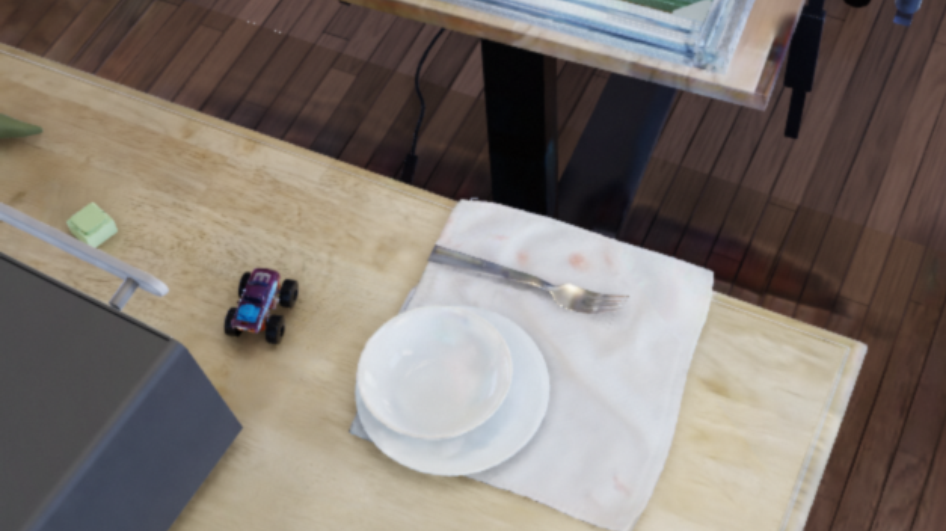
The toy monster truck at [240, 319] appears at a camera distance of 4.4 feet.
The white bowl at [444, 371] appears at a camera distance of 4.4 feet.
The dark grey toaster oven at [130, 462] appears at a camera distance of 3.7 feet.
The light green toy brick at [95, 220] appears at a camera distance of 4.6 feet.
The silver fork at [566, 296] appears at a camera distance of 4.6 feet.
The true width of the white bowl at [444, 371] is 0.4 feet.
